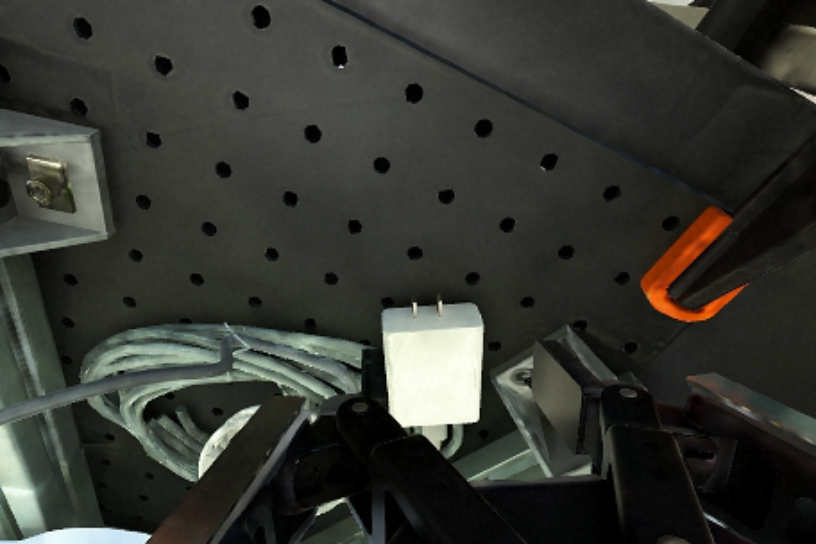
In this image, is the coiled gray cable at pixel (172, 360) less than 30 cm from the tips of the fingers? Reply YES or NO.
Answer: YES
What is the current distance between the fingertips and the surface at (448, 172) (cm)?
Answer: 6.7
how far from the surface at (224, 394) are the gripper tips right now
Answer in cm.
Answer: 12.8
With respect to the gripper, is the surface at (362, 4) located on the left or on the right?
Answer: left
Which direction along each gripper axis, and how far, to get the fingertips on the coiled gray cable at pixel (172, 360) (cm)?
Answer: left by 11.3; down by 1.3; forward by 3.5
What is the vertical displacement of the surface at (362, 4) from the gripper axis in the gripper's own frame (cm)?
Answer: up by 11.3
